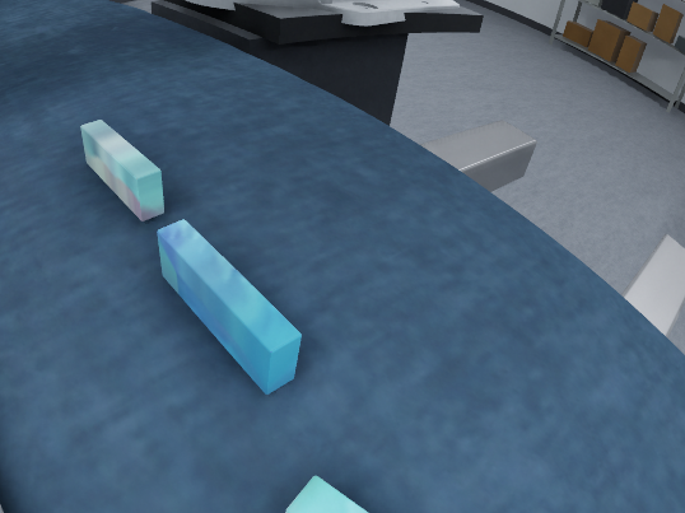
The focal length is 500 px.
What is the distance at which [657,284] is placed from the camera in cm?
21.8

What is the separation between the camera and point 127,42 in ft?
0.816

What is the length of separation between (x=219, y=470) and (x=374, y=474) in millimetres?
29

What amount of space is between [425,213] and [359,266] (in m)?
0.036

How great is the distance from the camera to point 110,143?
13.1cm

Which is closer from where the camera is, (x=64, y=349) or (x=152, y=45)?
(x=64, y=349)

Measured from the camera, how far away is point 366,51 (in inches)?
13.29

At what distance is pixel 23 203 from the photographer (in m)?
0.129

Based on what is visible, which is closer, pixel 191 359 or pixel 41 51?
pixel 191 359

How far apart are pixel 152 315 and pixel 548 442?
93 millimetres

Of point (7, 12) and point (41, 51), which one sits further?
point (7, 12)

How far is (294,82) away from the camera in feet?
0.717

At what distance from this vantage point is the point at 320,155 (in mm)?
169

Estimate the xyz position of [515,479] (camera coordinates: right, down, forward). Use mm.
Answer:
(37, 43, 90)

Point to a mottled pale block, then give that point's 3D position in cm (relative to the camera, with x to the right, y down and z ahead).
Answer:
(98, 148), at (-7.0, -3.5, 13.2)

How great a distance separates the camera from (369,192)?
15.6 centimetres

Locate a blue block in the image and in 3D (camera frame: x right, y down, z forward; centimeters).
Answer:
(210, 276), at (-2.6, 0.4, 9.6)

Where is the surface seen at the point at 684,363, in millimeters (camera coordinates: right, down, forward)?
(107, 27, 127)

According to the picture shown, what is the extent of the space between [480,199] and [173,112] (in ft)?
0.387
